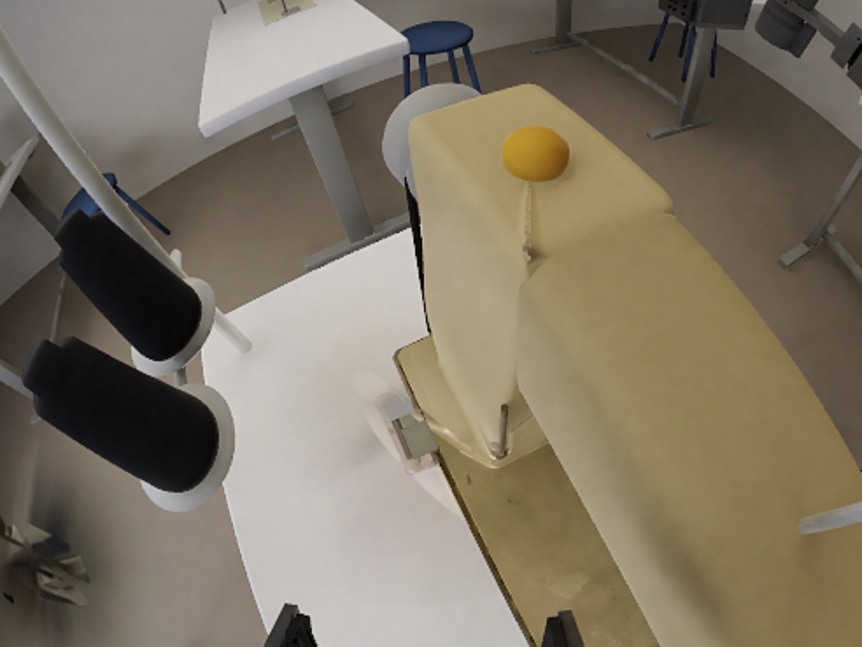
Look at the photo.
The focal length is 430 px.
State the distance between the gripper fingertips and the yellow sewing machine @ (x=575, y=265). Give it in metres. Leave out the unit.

0.123

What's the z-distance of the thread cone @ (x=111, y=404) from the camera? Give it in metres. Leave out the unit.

0.153

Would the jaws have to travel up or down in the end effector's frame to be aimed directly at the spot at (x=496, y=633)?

down

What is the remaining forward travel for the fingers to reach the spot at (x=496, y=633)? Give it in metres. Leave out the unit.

0.137

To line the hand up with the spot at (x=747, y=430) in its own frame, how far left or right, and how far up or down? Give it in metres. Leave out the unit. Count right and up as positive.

0.092, 0.055

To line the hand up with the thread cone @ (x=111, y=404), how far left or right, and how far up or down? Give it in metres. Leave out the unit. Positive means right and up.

-0.150, 0.040

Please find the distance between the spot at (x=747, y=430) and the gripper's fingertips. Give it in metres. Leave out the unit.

0.108

